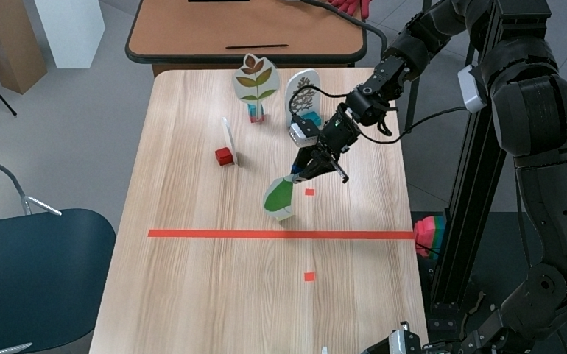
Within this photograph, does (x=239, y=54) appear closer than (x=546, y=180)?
No

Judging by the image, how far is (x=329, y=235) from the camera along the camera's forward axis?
4.450ft

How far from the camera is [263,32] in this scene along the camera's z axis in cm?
182.8

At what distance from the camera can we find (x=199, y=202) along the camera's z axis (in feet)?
4.67

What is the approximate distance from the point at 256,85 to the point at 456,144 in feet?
4.29

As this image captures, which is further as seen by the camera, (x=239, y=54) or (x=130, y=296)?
(x=239, y=54)

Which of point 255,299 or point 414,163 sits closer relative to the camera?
point 255,299

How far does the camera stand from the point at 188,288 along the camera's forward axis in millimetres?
1275

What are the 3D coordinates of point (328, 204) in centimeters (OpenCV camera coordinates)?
(9.5, 5.7, 141.3)

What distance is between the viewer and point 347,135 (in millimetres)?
1216

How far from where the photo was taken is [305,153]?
49.96 inches

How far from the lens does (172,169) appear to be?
149.3cm

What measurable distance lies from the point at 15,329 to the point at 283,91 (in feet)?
2.82

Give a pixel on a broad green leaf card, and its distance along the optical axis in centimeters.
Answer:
(283, 193), 130.2 centimeters

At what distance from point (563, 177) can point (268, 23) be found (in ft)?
3.78

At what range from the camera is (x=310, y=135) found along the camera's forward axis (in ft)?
3.85

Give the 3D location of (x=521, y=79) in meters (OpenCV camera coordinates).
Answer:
(0.322, -0.133, 0.917)

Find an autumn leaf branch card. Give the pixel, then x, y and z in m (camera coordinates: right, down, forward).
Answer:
(258, 71), at (-0.056, -0.234, 1.479)

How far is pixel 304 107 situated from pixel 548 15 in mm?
707
